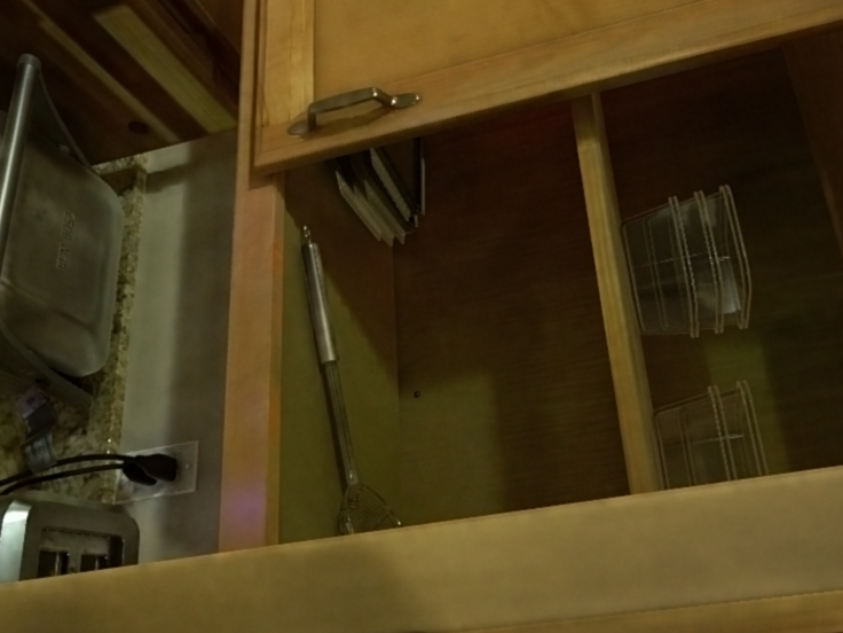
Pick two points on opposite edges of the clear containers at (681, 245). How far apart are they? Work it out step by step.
Real span: about 12.8 cm
Edges: (672, 198), (698, 330)
Apparent span = sqrt((698 - 672)^2 + (330 - 198)^2) = 135 px
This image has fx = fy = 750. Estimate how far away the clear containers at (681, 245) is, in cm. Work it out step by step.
Depth = focal length * real span / apparent span = 750 * 12.8 / 135 = 71.1 cm
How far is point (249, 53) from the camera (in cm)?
77.0
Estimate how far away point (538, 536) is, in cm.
9.8
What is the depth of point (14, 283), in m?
0.83
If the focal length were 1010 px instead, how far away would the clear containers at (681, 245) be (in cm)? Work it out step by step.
Depth = focal length * real span / apparent span = 1010 * 12.8 / 135 = 95.8 cm
